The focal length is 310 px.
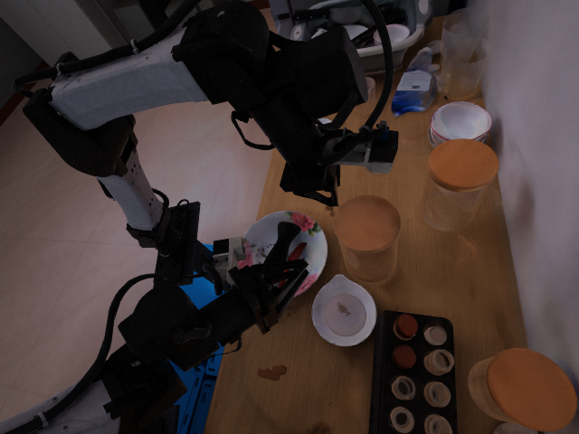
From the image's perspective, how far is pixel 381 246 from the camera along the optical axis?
1.491 ft

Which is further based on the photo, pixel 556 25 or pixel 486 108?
pixel 486 108

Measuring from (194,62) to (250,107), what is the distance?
62 millimetres

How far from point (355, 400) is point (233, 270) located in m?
0.317

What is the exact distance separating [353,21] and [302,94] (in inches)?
31.08

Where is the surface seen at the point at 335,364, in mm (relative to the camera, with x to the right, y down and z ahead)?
(81, 262, 541)

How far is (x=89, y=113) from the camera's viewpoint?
34.4 cm

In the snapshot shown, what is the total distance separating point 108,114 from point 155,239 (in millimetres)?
343

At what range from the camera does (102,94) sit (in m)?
0.324

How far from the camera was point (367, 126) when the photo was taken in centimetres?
34.3

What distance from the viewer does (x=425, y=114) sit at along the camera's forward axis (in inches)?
30.18

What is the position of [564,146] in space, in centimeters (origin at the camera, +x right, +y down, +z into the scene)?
(35.6, -9.2, 39.7)

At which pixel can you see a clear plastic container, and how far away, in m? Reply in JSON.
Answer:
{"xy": [457, 66], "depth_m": 0.692}

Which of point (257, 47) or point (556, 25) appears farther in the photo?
point (556, 25)

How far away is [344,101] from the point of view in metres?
0.300

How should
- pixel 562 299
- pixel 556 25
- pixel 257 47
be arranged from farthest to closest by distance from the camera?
pixel 556 25, pixel 562 299, pixel 257 47

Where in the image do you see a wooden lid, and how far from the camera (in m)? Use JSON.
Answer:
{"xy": [370, 219], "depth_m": 0.484}

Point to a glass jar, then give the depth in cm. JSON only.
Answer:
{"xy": [447, 202], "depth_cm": 52.3}

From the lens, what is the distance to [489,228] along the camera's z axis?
58.8cm

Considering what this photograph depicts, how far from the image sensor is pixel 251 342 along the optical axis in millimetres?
600
